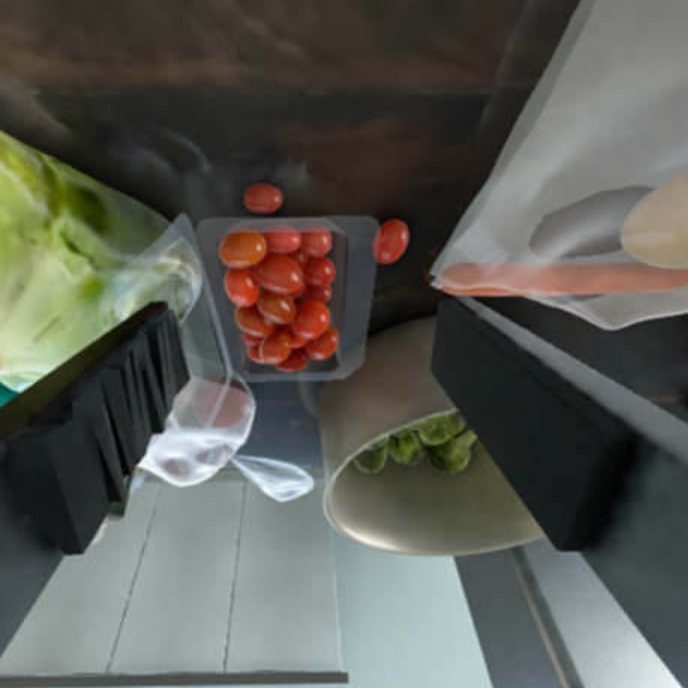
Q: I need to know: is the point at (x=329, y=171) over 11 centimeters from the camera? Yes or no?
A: yes
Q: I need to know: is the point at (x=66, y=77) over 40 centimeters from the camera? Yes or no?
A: no
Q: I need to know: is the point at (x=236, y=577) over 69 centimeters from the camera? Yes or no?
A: yes
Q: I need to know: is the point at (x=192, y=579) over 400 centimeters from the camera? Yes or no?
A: no
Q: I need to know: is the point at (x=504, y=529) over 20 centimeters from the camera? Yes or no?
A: yes
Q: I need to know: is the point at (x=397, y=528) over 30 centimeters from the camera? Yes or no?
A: yes
